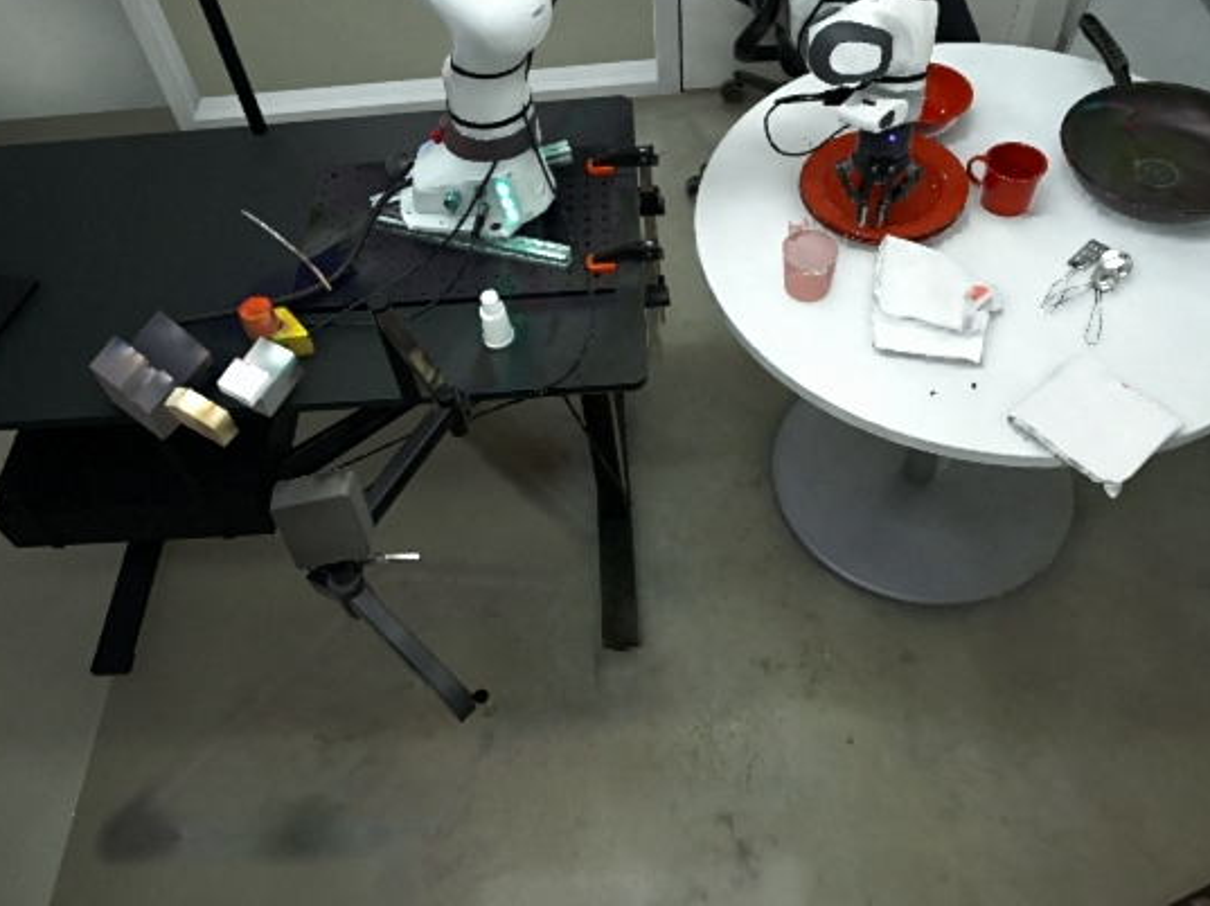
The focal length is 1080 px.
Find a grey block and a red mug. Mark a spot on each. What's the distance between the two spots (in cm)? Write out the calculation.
Grey block: pixel (147, 361), depth ~ 136.7 cm
Red mug: pixel (1015, 190), depth ~ 162.3 cm
Offset in the image plane ~ 123.2 cm
Depth offset = 162.3 - 136.7 = 25.6 cm
Distance = sqrt(offset in the image plane**2 + depth offset**2) = sqrt(123.2**2 + 25.6**2) = 125.8 cm
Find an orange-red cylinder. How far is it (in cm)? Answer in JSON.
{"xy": [264, 316], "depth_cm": 139.2}
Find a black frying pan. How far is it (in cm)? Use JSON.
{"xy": [1118, 156], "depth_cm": 173.1}
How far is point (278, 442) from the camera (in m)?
1.864
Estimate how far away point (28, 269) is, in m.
1.623
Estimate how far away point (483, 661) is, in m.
2.066
